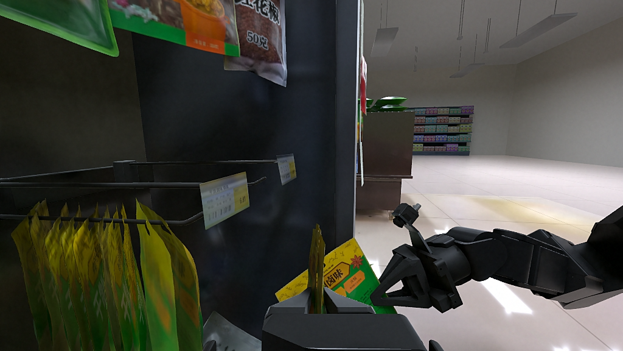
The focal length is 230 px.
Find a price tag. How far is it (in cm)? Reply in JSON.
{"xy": [219, 192], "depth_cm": 18.4}
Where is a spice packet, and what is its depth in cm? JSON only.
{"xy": [142, 338], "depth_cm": 19.6}
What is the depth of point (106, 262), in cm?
22.0
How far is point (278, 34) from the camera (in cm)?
33.5
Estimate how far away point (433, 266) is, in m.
0.317
